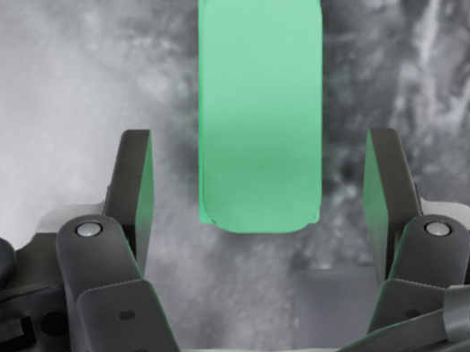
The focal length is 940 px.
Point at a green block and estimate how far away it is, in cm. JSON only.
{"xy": [255, 22], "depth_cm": 22.3}
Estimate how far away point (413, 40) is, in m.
0.262
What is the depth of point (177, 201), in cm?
26.3
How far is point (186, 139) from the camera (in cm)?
26.2
